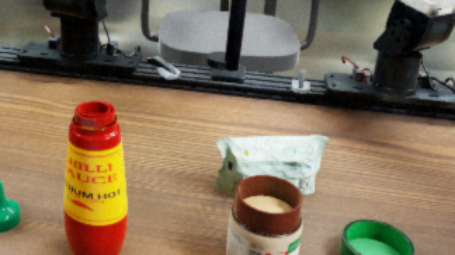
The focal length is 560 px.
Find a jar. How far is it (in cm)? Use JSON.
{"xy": [268, 244], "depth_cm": 48.7}
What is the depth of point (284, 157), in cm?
61.8
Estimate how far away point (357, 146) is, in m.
0.75
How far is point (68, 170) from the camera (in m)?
0.50
